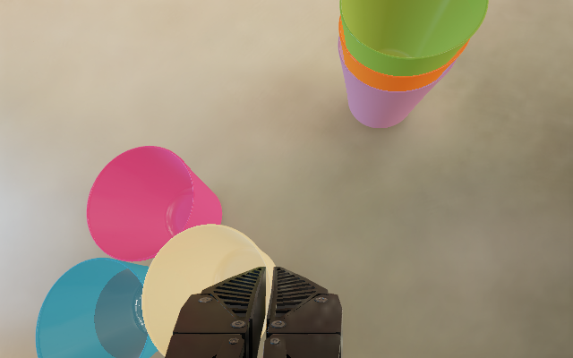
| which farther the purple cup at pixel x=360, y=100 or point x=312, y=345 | the purple cup at pixel x=360, y=100 |
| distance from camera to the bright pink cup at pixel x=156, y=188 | 10.1 inches |
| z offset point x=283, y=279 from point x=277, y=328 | 1.9 inches |
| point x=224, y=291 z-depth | 5.2 inches |
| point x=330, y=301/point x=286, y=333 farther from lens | point x=330, y=301 |
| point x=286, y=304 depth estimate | 4.7 inches |
